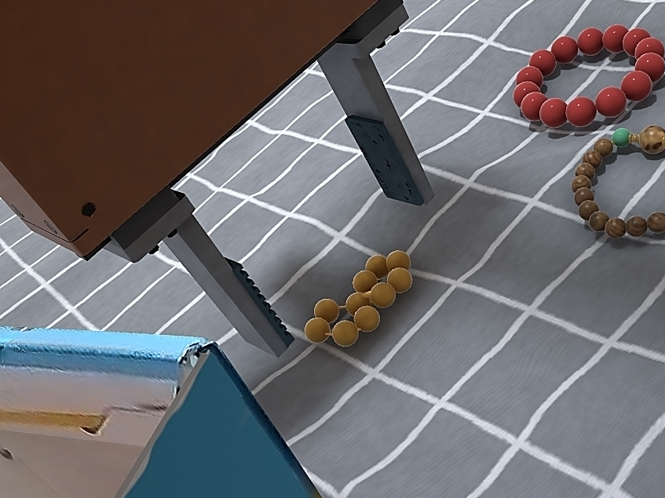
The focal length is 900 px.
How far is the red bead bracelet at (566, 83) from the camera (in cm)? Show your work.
Real span ≈ 7.2 cm
Opposite edges: (513, 100), (664, 52)
Span in the image = √((664 − 513)² + (100 − 52)²) = 158 px
Distance = focal length × real span ÷ span in the image = 900 × 7.2 ÷ 158 = 41.0 cm
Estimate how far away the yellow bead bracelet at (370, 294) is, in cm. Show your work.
Real span ≈ 5.2 cm
Opposite edges: (314, 342), (410, 261)
Span in the image = √((410 − 314)² + (342 − 261)²) = 126 px
Distance = focal length × real span ÷ span in the image = 900 × 5.2 ÷ 126 = 37.1 cm
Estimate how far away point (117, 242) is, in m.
0.27
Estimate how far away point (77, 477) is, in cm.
28.5
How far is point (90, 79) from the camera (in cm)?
25.3
